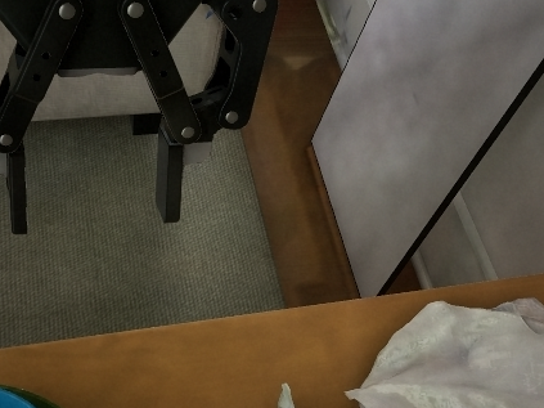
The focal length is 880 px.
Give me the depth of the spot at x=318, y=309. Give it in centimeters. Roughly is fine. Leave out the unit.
45
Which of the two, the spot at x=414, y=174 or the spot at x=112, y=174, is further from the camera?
spot at x=112, y=174
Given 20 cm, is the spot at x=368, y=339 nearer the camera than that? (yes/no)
No.
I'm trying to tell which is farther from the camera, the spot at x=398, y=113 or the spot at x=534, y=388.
spot at x=398, y=113
